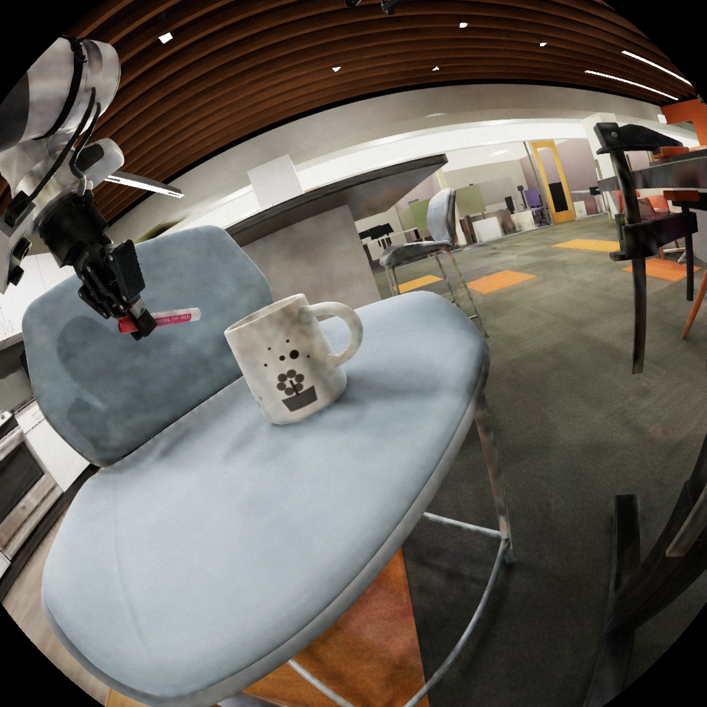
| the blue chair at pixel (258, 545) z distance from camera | 14.2 cm. |
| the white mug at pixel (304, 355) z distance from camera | 25.8 cm. |
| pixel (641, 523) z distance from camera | 39.6 cm. |
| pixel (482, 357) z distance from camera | 27.7 cm. |
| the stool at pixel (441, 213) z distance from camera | 160.2 cm. |
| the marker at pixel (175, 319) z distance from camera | 31.7 cm. |
